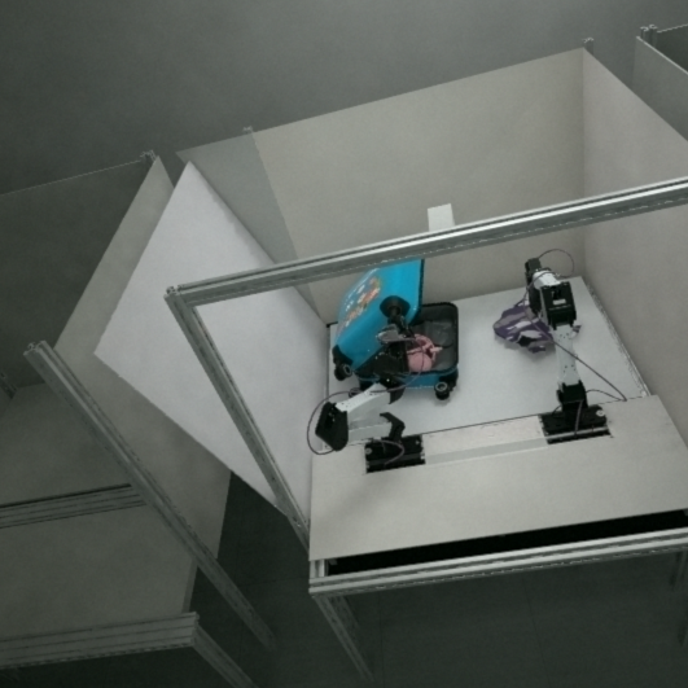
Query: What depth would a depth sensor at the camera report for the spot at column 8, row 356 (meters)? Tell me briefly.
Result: 2.83 meters.
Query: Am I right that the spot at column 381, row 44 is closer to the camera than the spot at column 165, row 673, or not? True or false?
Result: false
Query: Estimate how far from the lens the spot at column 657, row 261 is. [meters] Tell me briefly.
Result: Somewhere near 1.72 meters.
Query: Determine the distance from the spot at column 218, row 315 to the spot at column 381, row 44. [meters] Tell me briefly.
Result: I get 1.83 meters.
